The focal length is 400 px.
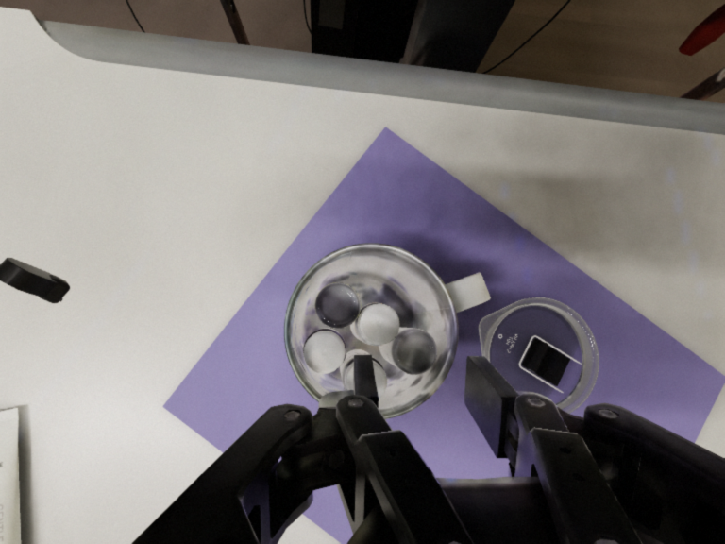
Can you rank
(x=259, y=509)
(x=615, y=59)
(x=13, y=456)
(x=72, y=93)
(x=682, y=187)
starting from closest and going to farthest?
(x=259, y=509)
(x=13, y=456)
(x=72, y=93)
(x=682, y=187)
(x=615, y=59)

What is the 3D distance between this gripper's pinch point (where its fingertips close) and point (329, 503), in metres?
0.163

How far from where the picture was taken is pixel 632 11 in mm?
1191

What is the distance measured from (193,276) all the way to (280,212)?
7.8cm

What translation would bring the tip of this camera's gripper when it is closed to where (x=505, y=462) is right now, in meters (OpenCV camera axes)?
(0.080, 0.093, 0.118)

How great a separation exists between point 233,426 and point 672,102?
44.3cm

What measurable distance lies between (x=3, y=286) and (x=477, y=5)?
47.4 centimetres

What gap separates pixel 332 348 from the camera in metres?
0.200

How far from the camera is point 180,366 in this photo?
0.912 feet

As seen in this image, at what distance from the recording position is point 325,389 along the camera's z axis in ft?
0.695

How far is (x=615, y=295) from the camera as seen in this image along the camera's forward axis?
30.6cm

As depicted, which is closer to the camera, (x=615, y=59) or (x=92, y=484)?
(x=92, y=484)

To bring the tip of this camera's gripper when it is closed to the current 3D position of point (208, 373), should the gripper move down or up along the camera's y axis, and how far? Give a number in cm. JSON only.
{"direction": "down", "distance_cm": 2.7}

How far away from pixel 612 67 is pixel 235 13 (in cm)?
123.0

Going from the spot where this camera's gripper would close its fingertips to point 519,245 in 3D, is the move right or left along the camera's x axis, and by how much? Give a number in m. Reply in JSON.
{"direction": "right", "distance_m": 0.099}

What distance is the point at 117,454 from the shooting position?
0.878ft

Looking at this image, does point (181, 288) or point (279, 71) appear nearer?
point (181, 288)

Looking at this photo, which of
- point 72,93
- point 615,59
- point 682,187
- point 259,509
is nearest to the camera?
point 259,509

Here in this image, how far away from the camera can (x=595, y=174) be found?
0.321 meters

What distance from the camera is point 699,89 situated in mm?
409

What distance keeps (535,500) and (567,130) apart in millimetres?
320

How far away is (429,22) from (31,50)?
0.358 m

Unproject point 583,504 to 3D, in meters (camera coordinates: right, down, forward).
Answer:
(0.041, 0.043, 0.073)

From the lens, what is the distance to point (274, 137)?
0.305m

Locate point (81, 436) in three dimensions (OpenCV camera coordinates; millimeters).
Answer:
(-190, 111, 267)

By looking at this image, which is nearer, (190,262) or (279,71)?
(190,262)

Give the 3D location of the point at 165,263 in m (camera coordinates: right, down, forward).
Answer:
(-0.143, -0.006, 0.287)
